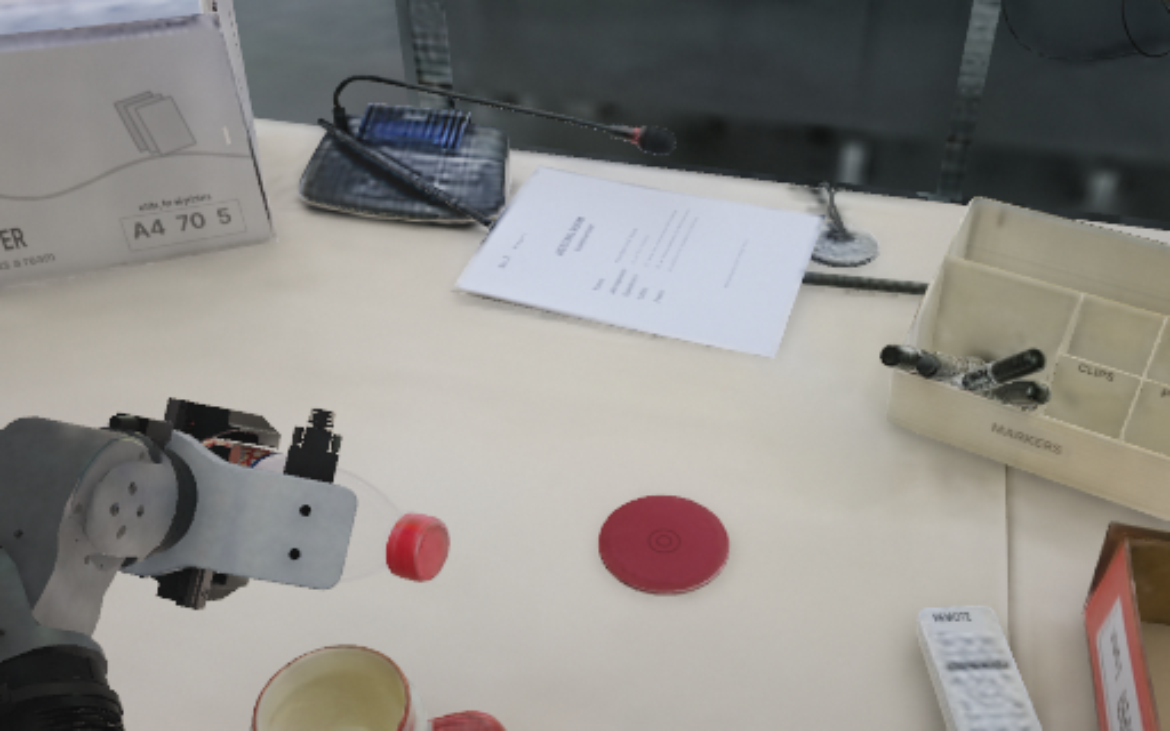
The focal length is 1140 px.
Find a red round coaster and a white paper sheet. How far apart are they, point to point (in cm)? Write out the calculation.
Red round coaster: at (677, 565), depth ≈ 76.0 cm
White paper sheet: at (599, 229), depth ≈ 106.5 cm
Difference across the image ≈ 26.6 cm
Depth difference = 106.5 - 76.0 = 30.5 cm
Straight-line distance = √(difference across the image² + depth difference²) = √(26.6² + 30.5²) = 40.5 cm
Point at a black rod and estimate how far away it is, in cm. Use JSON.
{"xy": [869, 284], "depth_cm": 100.3}
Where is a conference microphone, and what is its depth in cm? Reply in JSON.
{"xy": [403, 138], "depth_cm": 115.0}
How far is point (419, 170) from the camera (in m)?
1.126
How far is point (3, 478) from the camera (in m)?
0.423
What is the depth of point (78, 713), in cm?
38.1
